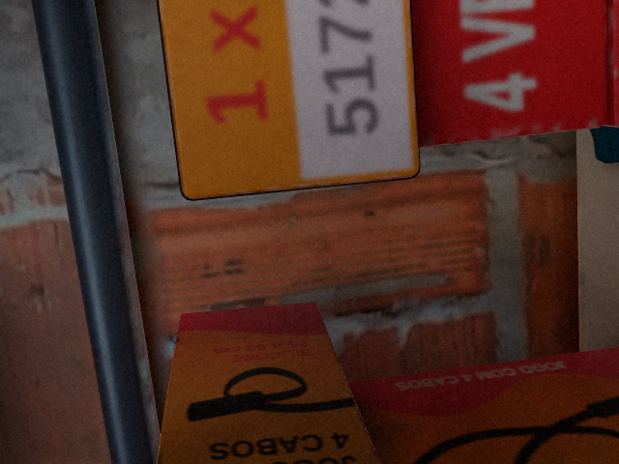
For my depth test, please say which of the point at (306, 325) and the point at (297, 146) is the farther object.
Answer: point at (306, 325)
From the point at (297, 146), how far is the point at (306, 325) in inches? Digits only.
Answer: 7.8
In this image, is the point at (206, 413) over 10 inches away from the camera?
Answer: no
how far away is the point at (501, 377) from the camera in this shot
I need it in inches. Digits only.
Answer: 11.5
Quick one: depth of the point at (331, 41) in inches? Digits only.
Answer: 2.7
